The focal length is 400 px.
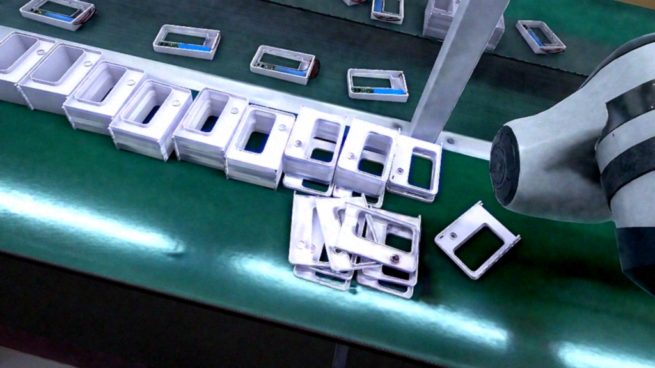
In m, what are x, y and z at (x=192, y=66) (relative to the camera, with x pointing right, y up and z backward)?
(-0.220, 0.191, -0.642)

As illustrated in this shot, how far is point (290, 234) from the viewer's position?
1.585 ft

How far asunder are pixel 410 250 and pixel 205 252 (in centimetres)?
24.7

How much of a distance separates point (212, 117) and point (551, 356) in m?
0.524

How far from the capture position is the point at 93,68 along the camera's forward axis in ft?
1.799

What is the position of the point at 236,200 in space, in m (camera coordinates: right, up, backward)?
(-0.115, -0.021, -0.501)

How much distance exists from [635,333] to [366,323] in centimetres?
32.3

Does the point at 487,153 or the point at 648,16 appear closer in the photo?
the point at 487,153

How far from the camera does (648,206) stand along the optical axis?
0.228 meters

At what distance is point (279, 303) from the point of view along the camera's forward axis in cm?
43.2

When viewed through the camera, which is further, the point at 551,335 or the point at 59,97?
the point at 59,97

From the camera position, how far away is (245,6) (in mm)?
760

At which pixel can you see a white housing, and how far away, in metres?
(68,22), 0.644 metres

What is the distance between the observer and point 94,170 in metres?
0.499

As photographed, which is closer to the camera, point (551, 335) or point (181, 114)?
point (551, 335)

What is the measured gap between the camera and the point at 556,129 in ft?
0.945

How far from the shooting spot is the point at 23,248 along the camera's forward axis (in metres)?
0.430

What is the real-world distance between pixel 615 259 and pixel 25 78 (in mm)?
813
